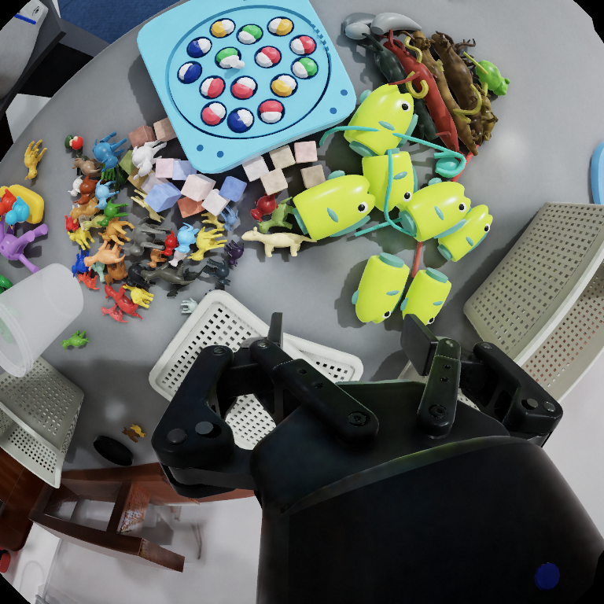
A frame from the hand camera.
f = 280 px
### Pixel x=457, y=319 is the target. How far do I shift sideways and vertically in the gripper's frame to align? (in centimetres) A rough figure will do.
In the gripper's frame, pointing the fingers straight at pixel x=457, y=319 calls for a shift of 19cm right and 7cm down.

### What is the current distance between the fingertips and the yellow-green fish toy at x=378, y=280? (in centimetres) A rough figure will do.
12cm, roughly.

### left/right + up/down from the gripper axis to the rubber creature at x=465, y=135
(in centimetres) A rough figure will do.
Move 15cm right and 16cm up to align with the rubber creature at x=465, y=135.

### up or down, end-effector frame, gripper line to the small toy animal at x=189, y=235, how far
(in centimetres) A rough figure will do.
Approximately 4cm up.

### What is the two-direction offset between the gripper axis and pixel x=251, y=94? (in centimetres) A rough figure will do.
7cm left and 17cm up in the gripper's frame.

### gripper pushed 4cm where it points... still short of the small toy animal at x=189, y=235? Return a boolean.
true

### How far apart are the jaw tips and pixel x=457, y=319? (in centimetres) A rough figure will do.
I'd put it at 25cm.

